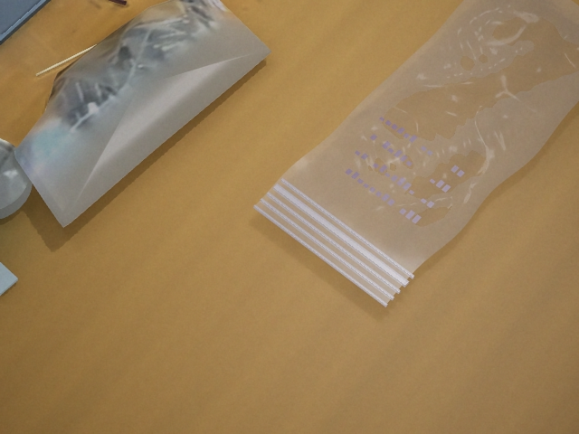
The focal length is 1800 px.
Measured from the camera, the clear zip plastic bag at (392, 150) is 71.3 cm away.
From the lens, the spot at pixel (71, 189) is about 68.8 cm away.
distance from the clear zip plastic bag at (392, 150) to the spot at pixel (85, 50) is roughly 13.5 cm
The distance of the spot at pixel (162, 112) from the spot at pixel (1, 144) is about 6.5 cm.
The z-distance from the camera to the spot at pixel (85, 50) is 74.0 cm.
